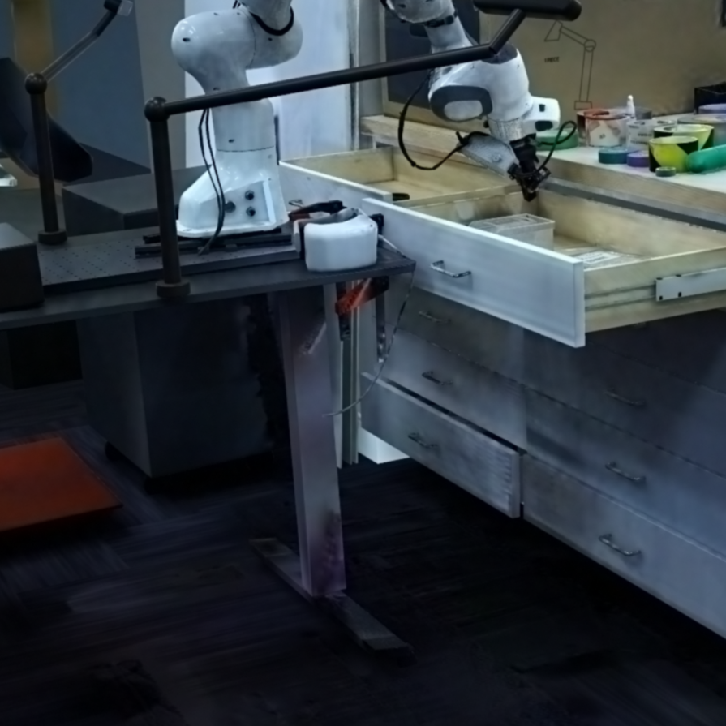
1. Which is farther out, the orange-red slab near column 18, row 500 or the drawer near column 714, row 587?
The orange-red slab
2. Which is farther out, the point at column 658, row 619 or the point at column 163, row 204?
The point at column 658, row 619
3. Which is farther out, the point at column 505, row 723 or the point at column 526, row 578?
The point at column 526, row 578
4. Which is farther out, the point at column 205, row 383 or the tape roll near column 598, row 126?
The point at column 205, row 383
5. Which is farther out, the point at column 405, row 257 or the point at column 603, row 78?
The point at column 603, row 78
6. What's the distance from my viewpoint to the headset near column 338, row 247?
About 2.86 m
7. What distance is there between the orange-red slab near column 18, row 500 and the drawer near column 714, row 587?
About 1.73 m
